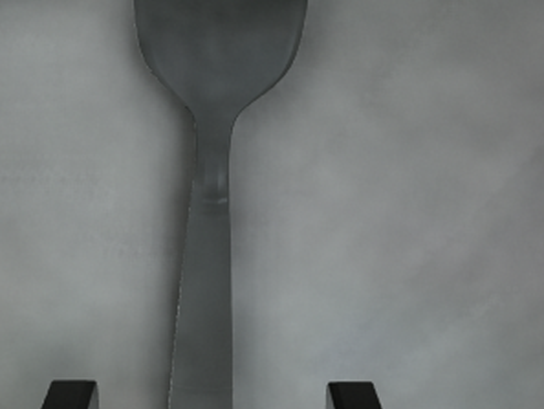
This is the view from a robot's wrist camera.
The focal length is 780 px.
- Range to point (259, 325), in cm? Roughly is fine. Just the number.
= 18
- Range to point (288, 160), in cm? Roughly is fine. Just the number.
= 15
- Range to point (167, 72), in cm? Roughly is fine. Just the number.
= 13
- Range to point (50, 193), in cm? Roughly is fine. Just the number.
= 15
